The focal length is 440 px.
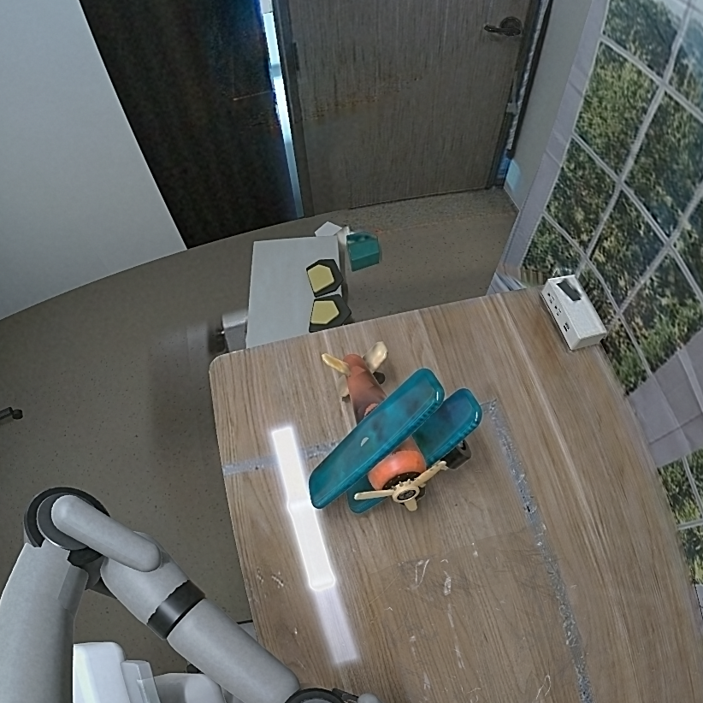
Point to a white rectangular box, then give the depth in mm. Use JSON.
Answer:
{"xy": [571, 321], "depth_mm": 746}

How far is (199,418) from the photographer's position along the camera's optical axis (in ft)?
5.412

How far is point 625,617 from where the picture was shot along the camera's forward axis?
0.534 meters

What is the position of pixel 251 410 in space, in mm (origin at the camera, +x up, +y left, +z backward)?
(-100, 171, -733)

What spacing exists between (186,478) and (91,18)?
169.3 centimetres

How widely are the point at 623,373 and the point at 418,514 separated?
47.9 cm

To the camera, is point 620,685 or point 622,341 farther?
point 622,341

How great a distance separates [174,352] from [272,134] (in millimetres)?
1009

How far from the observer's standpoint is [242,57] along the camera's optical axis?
132.4 centimetres

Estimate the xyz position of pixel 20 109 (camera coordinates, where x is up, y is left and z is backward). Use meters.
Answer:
(0.917, 1.203, -1.137)

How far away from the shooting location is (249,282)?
1954 mm

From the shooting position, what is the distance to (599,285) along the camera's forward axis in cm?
75.0

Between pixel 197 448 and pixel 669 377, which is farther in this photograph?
pixel 197 448

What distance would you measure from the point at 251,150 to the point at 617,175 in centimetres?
150.6

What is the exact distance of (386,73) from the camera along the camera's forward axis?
5.030 feet

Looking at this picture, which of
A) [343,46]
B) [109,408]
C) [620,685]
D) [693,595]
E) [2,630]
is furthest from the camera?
[109,408]

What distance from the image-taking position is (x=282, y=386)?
753 millimetres

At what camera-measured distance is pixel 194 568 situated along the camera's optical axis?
137.4cm
